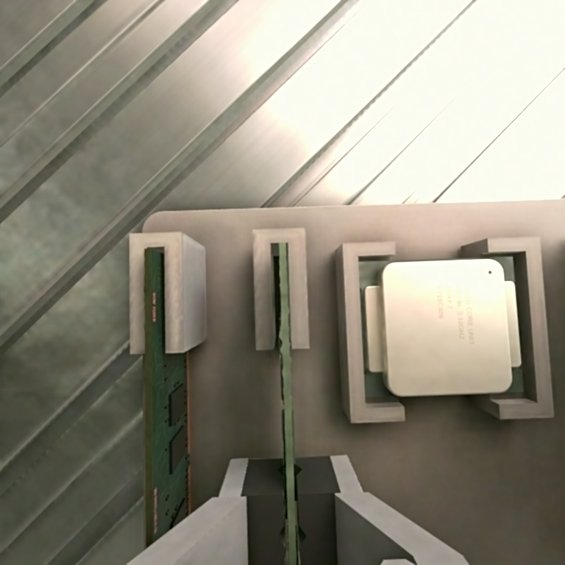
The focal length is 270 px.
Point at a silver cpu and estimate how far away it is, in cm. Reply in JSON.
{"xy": [439, 306], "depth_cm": 8.7}
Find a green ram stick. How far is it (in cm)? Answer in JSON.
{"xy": [288, 471], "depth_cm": 6.1}
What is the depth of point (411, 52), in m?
0.116
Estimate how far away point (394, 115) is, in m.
0.114
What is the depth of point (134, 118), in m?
0.114
